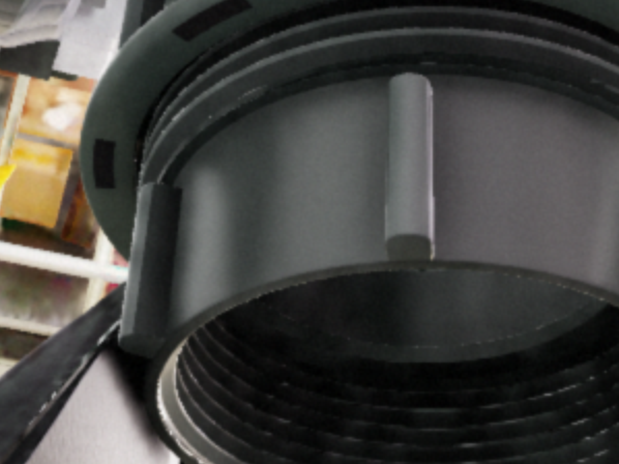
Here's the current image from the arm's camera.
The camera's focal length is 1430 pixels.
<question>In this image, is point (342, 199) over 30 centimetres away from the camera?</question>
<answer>No</answer>
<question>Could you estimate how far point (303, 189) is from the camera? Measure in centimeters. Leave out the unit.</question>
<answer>11.5</answer>
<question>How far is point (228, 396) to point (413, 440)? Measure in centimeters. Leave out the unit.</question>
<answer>2.2</answer>
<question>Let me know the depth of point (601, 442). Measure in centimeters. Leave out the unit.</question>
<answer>14.3</answer>
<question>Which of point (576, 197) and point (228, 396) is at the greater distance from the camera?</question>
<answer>point (228, 396)</answer>
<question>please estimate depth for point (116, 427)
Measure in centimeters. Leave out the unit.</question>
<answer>12.7</answer>
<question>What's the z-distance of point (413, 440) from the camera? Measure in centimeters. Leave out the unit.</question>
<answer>15.4</answer>
